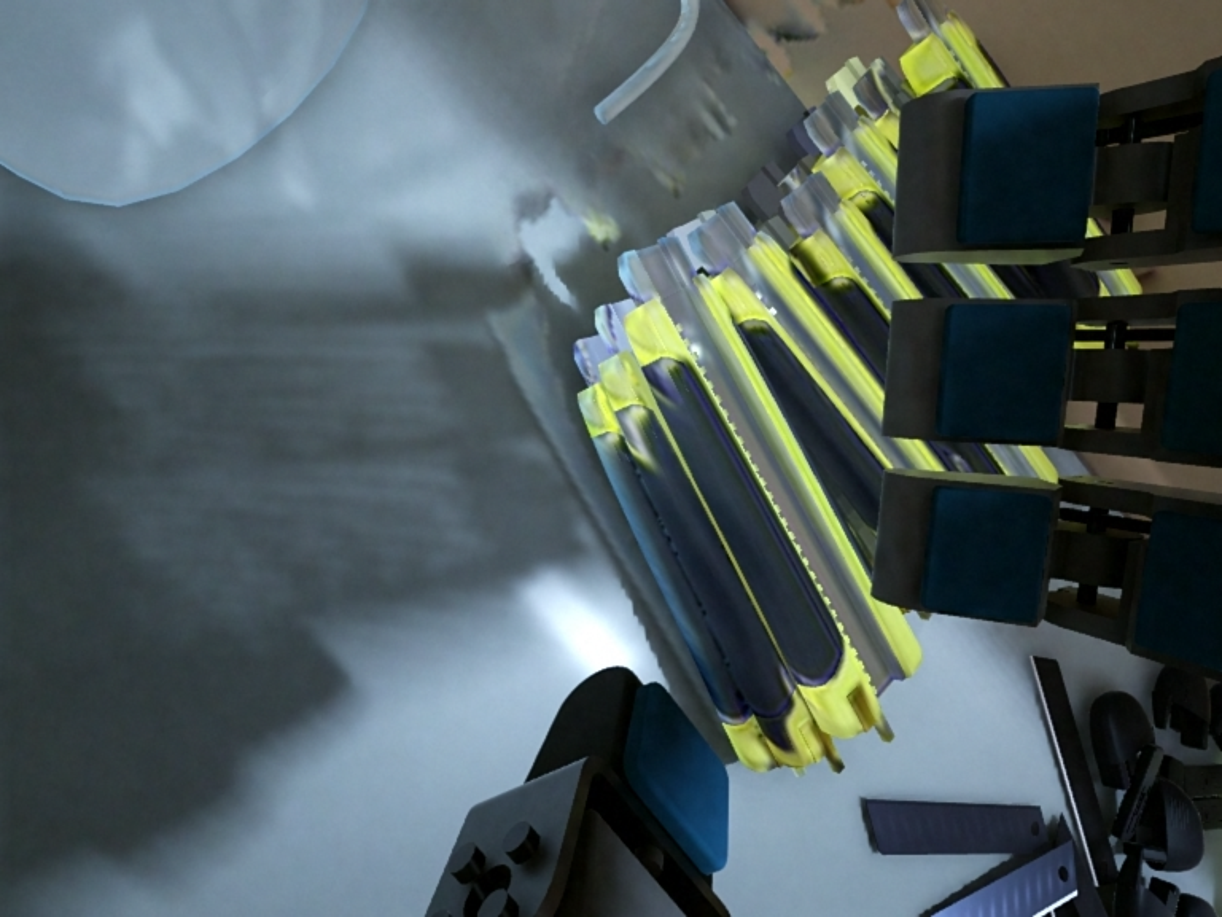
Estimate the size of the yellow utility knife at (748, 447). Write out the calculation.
Physical size ~ 14.2 cm
Opposite edges: (647, 247), (894, 736)
Size in the image = sqrt((894 - 647)**2 + (736 - 247)**2) = 548 px
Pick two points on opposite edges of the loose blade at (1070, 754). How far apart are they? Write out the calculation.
Physical size ~ 9.7 cm
Opposite edges: (1043, 657), (1108, 885)
Size in the image = sqrt((1108 - 1043)**2 + (885 - 657)**2) = 237 px
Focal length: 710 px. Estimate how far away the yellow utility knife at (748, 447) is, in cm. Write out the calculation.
Depth = focal length * physical size / size in the image = 710 * 14.2 / 548 = 18.4 cm
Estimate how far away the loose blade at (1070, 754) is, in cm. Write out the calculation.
Depth = focal length * physical size / size in the image = 710 * 9.7 / 237 = 29.1 cm
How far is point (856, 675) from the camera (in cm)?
18.2
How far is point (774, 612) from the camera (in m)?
0.180
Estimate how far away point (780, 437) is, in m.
0.183
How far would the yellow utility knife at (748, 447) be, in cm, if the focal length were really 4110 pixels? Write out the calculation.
Depth = focal length * physical size / size in the image = 4110 * 14.2 / 548 = 106.5 cm
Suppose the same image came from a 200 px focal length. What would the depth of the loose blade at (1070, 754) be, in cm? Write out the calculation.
Depth = focal length * physical size / size in the image = 200 * 9.7 / 237 = 8.2 cm
